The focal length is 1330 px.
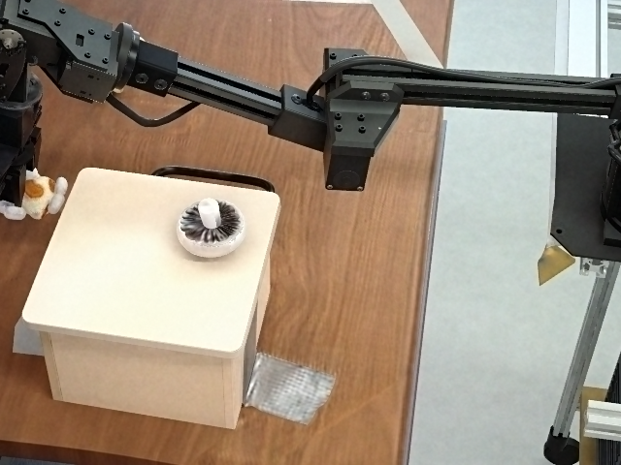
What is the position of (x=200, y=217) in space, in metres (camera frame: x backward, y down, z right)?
(-0.932, -0.011, -0.077)

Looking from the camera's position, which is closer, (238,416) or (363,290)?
(238,416)

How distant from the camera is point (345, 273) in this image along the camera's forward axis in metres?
1.063

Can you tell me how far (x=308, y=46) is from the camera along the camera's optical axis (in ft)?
4.090

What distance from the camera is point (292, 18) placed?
50.13 inches

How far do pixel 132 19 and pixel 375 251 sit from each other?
1.188 ft

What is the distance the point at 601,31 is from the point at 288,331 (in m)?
0.444

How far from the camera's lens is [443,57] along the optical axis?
124.5 cm

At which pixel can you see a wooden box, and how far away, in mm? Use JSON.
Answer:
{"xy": [157, 302], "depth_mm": 907}

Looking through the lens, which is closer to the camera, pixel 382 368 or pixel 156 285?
pixel 156 285

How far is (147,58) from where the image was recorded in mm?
921

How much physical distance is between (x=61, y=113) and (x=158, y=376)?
1.121ft

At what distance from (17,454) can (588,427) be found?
1.371ft

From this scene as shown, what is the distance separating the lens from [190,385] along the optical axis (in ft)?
3.054

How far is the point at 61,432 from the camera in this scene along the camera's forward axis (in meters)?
0.957

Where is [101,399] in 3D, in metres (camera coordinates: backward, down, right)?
(-0.964, 0.121, -0.151)

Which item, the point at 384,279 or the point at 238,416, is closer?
the point at 238,416

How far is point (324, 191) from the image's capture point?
1.123 metres
